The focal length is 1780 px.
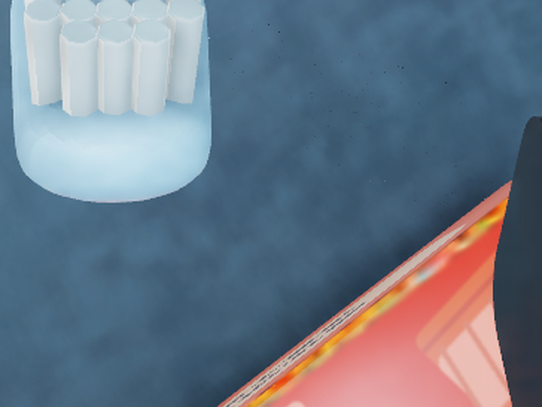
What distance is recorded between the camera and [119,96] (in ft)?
0.43

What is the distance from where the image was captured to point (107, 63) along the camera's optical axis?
12.9cm

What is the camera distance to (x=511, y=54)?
40.8cm

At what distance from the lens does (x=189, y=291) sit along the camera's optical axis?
39.5 centimetres

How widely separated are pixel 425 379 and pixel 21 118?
0.22 metres

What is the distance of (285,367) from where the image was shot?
359mm

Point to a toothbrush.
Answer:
[76, 118]

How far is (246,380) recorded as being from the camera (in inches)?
15.53

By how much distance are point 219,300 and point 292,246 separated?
20 mm

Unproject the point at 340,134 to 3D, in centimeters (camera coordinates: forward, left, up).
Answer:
(40.2, -1.5, 1.5)

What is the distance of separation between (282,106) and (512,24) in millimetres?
56

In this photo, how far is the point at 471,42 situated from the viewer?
1.337ft

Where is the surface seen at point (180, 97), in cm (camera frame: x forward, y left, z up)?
(13.5, 0.7, 0.8)

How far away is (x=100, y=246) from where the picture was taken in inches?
15.51
